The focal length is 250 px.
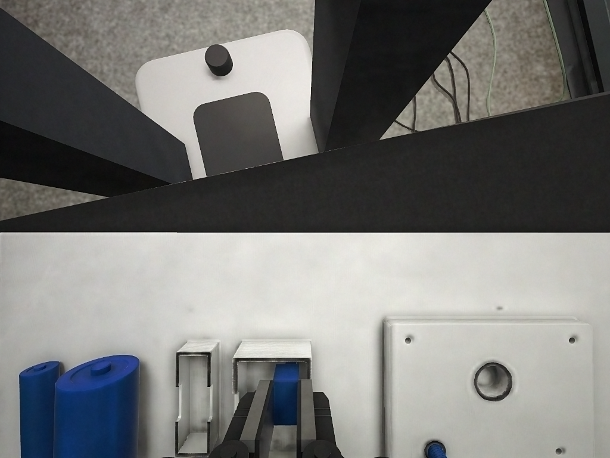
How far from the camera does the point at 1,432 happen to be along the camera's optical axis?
0.468 feet

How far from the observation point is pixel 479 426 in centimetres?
13.5

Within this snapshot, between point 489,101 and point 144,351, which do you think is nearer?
point 144,351

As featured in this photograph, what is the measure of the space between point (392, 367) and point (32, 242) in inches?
8.54

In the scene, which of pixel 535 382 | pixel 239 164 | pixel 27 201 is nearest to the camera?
pixel 535 382

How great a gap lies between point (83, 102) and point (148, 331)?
1.310ft

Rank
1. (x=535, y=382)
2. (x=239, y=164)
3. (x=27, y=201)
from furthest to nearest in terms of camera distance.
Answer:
(x=27, y=201) → (x=239, y=164) → (x=535, y=382)

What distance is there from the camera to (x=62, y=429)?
4.35 inches

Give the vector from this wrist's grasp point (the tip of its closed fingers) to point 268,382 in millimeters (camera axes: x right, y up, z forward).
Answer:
(-8, 11, 2)

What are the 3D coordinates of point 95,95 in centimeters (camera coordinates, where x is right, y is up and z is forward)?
(-32.8, 20.9, 38.8)

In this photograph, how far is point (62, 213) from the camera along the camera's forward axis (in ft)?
0.494

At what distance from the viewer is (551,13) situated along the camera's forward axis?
3.047 feet

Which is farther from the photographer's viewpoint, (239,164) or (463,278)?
(239,164)

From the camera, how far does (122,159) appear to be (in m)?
0.417

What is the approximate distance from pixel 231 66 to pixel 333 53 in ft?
1.618

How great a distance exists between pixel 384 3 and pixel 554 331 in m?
0.274

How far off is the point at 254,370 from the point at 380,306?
8.2 centimetres

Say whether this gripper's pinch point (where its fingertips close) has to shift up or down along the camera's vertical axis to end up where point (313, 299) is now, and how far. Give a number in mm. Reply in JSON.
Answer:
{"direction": "up", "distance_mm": 40}

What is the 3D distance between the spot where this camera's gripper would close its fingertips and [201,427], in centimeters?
6.8

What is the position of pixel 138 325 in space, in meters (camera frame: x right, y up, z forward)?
(-0.096, -0.056, 0.144)

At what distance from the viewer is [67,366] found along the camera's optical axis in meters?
0.143

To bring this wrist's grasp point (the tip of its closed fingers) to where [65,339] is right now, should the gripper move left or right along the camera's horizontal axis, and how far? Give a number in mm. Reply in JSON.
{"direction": "left", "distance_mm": 129}

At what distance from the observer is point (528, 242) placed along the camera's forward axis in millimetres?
145

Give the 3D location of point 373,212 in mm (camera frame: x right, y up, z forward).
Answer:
(42, 10, 151)

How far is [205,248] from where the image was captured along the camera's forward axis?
144 mm

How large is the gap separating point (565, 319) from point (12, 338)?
0.319 metres
